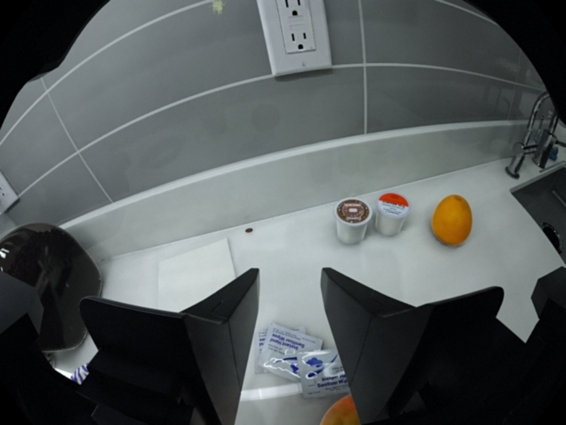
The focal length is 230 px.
- camera-to-yellow-orange fruit @ (447, 229) distance: 23.6 cm.
- the pod @ (349, 208) ↔ pixel (177, 305) distance: 26.1 cm.
- depth of the wipe packet @ (274, 347): 21.1 cm.
- camera proximity the pod @ (349, 208) vs pixel (223, 26): Pixel (223, 26).
